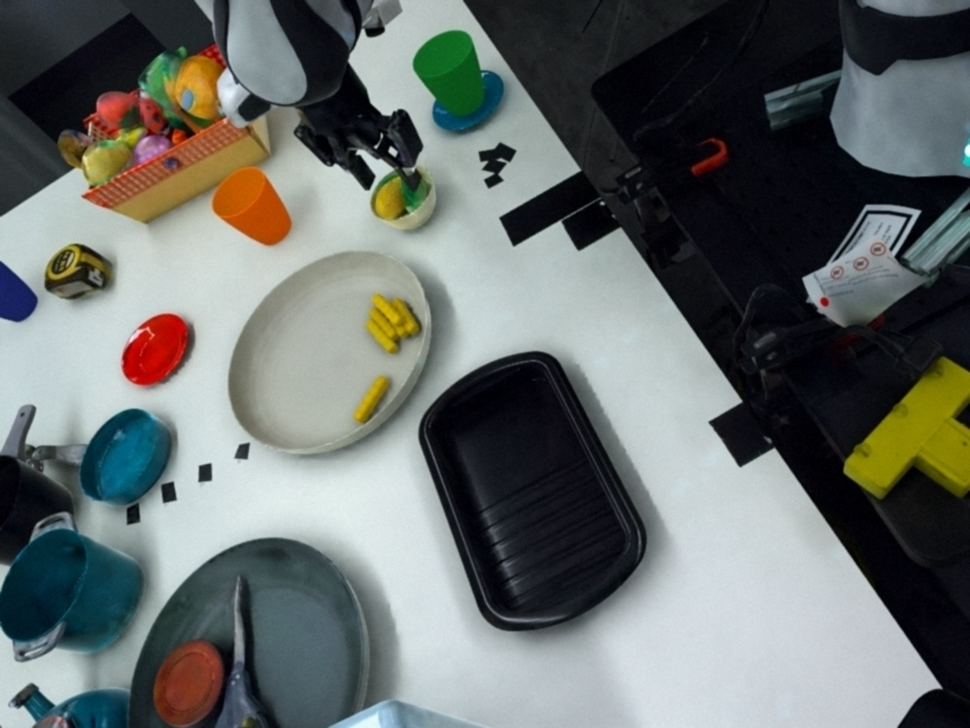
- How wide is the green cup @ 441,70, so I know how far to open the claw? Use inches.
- Approximately 2.7 in.
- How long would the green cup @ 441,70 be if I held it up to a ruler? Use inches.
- close to 3.9 in
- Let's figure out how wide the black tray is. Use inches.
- About 6.0 in, judging by the image.
